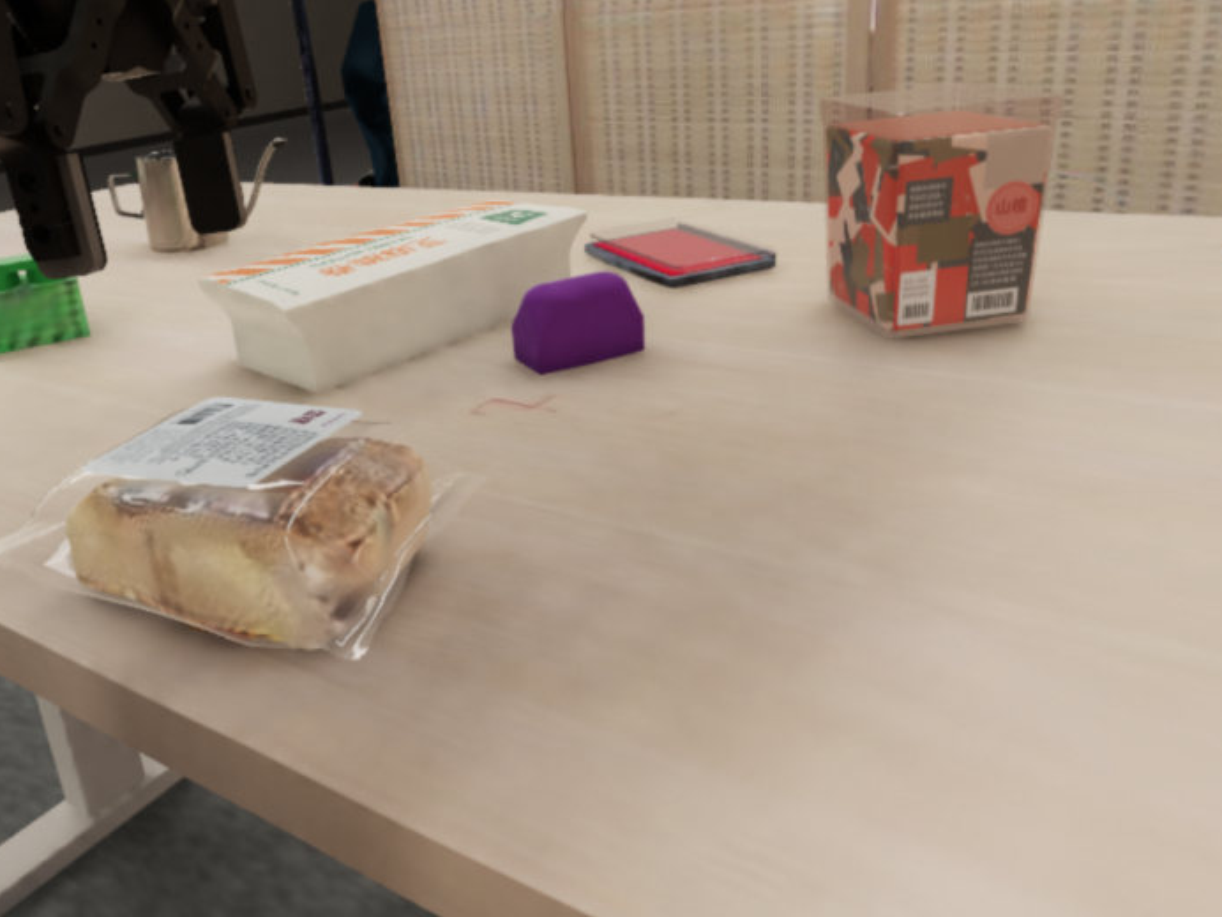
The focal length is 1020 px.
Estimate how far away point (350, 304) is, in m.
0.519
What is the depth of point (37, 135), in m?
0.305
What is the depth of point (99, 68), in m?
0.321
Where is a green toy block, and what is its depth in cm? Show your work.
Position in the image: (30, 315)
Edges: (18, 254), (36, 346)
Span in pixels = √((36 - 18)² + (346 - 254)²) = 94 px
Physical span ≈ 5.8 cm
Distance from the camera = focal length × physical span / span in pixels = 1020 × 5.8 / 94 = 62.9 cm
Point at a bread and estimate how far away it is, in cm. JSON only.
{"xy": [283, 485], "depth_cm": 31.2}
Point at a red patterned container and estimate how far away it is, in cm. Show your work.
Position in the image: (927, 225)
Edges: (941, 85), (951, 330)
Span in pixels = √((951 - 941)² + (330 - 85)²) = 245 px
Physical span ≈ 12.9 cm
Distance from the camera = focal length × physical span / span in pixels = 1020 × 12.9 / 245 = 53.7 cm
